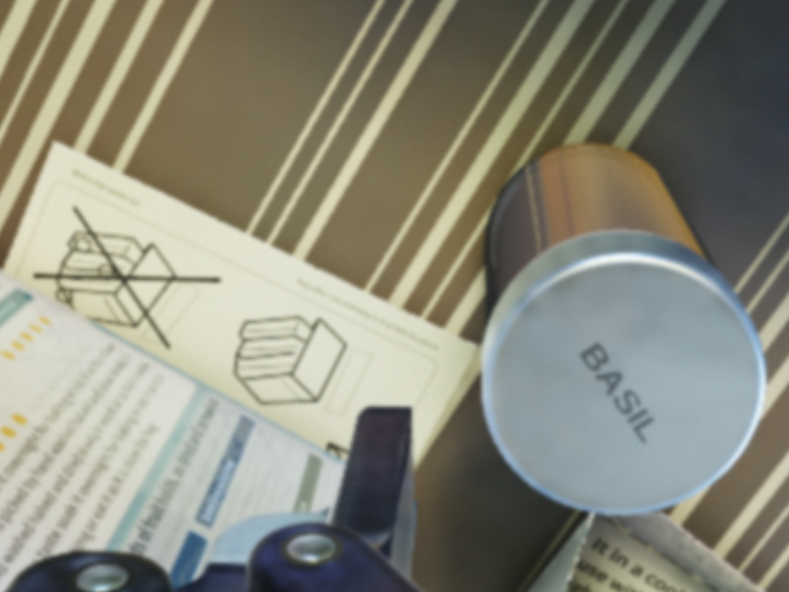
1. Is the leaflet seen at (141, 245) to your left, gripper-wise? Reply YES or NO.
YES
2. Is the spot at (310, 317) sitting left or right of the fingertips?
left
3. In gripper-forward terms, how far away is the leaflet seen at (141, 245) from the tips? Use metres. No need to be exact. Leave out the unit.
0.12
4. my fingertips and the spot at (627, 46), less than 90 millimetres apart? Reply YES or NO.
NO
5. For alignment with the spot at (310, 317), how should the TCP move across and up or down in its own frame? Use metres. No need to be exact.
left: 0.06, down: 0.02
